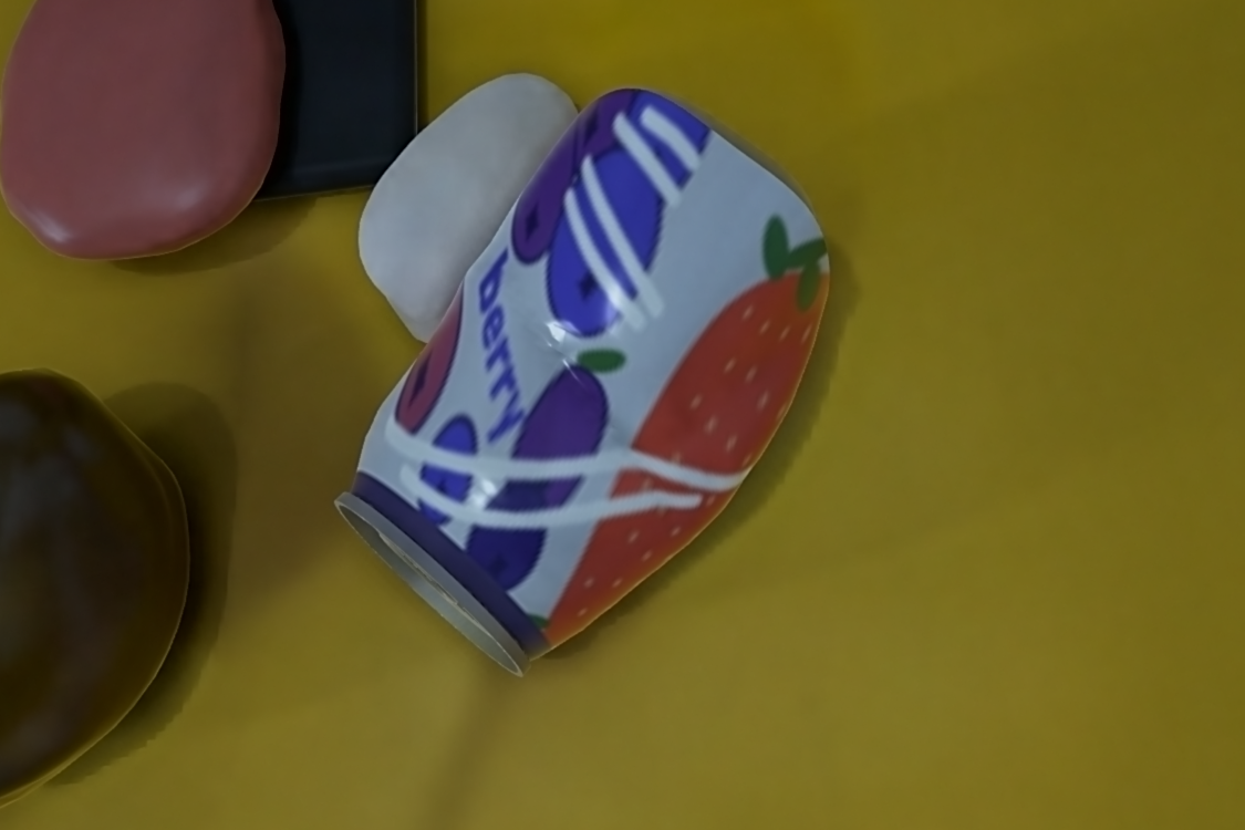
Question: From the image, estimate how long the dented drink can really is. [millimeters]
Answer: 116

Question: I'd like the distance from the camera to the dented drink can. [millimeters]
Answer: 152

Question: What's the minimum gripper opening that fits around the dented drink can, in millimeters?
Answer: 71

